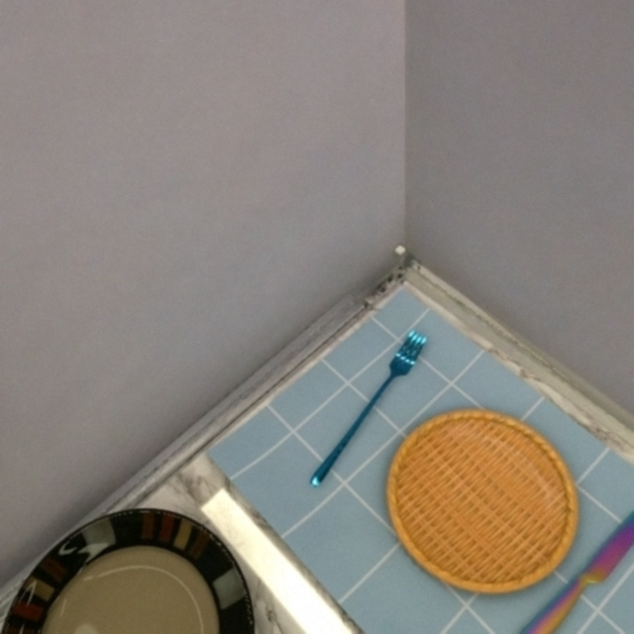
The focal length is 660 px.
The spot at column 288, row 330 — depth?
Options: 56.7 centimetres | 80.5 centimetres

80.5 centimetres

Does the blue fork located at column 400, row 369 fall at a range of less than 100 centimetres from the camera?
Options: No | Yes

Yes

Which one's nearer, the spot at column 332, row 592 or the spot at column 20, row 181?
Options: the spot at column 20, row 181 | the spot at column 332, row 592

the spot at column 20, row 181

